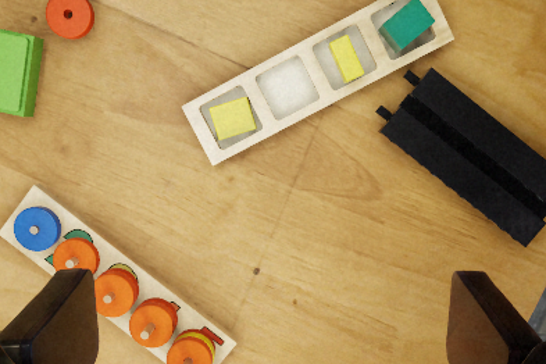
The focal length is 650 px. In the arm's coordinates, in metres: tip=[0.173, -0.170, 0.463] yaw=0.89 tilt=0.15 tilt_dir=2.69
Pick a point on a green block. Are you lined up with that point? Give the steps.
Green block: at (413, 14)
Where the gripper would land: (293, 170)
Error right in the image ≈ 0.088 m
Error up in the image ≈ 0.118 m
Image right, in the arm's axes = (cos(yaw), sin(yaw)) = (cos(0.89), sin(0.89)) = (0.629, 0.777)
Image up, in the arm's axes = (-sin(yaw), cos(yaw)) = (-0.777, 0.629)
Move = error right * image right + error up * image up = 0.088 * (0.629, 0.777) + 0.118 * (-0.777, 0.629) = (-0.036, 0.143) m
Target = tip + move = (0.173, -0.170) + (-0.036, 0.143) = (0.137, -0.027) m
Length of the move = sqrt((-0.036)^2 + 0.143^2) = 0.147 m
Lined up (within 0.02 m)? 0.147 >= 0.02, so no
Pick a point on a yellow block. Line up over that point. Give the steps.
Yellow block: at (353, 68)
Where the gripper would land: (293, 170)
Error right in the image ≈ 0.046 m
Error up in the image ≈ 0.080 m
Image right, in the arm's axes = (cos(yaw), sin(yaw)) = (cos(0.89), sin(0.89)) = (0.629, 0.777)
Image up, in the arm's axes = (-sin(yaw), cos(yaw)) = (-0.777, 0.629)
Move = error right * image right + error up * image up = 0.046 * (0.629, 0.777) + 0.080 * (-0.777, 0.629) = (-0.033, 0.086) m
Target = tip + move = (0.173, -0.170) + (-0.033, 0.086) = (0.140, -0.084) m
Length of the move = sqrt((-0.033)^2 + 0.086^2) = 0.092 m
Lined up already (within 0.02 m)? 0.092 >= 0.02, so no
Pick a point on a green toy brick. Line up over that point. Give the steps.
Green toy brick: at (18, 79)
Where the gripper would land: (293, 170)
Error right in the image ≈ -0.215 m
Error up in the image ≈ 0.073 m
Image right, in the arm's axes = (cos(yaw), sin(yaw)) = (cos(0.89), sin(0.89)) = (0.629, 0.777)
Image up, in the arm's axes = (-sin(yaw), cos(yaw)) = (-0.777, 0.629)
Move = error right * image right + error up * image up = -0.215 * (0.629, 0.777) + 0.073 * (-0.777, 0.629) = (-0.192, -0.121) m
Target = tip + move = (0.173, -0.170) + (-0.192, -0.121) = (-0.019, -0.291) m
Length of the move = sqrt((-0.192)^2 + (-0.121)^2) = 0.227 m
Lined up already (within 0.02 m)? 0.227 >= 0.02, so no
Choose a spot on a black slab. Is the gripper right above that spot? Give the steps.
Black slab: at (492, 175)
Where the gripper would land: (293, 170)
Error right in the image ≈ 0.161 m
Error up in the image ≈ -0.003 m
Image right, in the arm's axes = (cos(yaw), sin(yaw)) = (cos(0.89), sin(0.89)) = (0.629, 0.777)
Image up, in the arm's axes = (-sin(yaw), cos(yaw)) = (-0.777, 0.629)
Move = error right * image right + error up * image up = 0.161 * (0.629, 0.777) + (-0.003) * (-0.777, 0.629) = (0.104, 0.123) m
Target = tip + move = (0.173, -0.170) + (0.104, 0.123) = (0.277, -0.047) m
Length of the move = sqrt(0.104^2 + 0.123^2) = 0.161 m
Lined up (within 0.02 m)? 0.161 >= 0.02, so no
